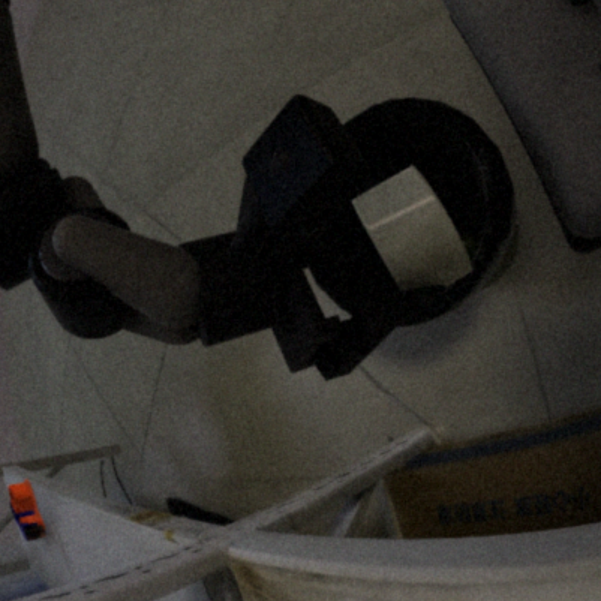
The photo places pixel x=435, y=251 at a depth of 236 mm.
The distance from the camera to pixel x=149, y=304 is 197 mm.
In the comparison between pixel x=492, y=207 and pixel x=6, y=66, the closer to the camera is pixel x=6, y=66.
The distance from pixel x=492, y=207 to pixel x=567, y=459 is 328 mm.
In this image, the depth of pixel x=63, y=290 is roughly 187 mm.
The distance from pixel x=6, y=66 to pixel x=589, y=131 is 562 mm.
The distance between the lens and pixel x=567, y=459 is 446 mm.
The depth of pixel x=589, y=131 is 406 mm.
